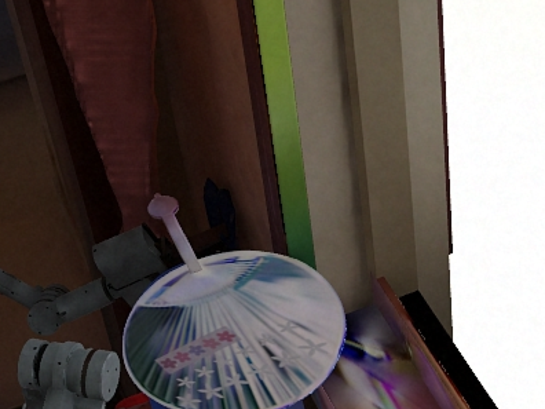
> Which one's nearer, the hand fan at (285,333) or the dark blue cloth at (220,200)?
The hand fan.
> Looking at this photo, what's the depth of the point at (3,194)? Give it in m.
3.80 meters.
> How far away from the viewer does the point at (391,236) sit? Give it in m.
1.98 meters.
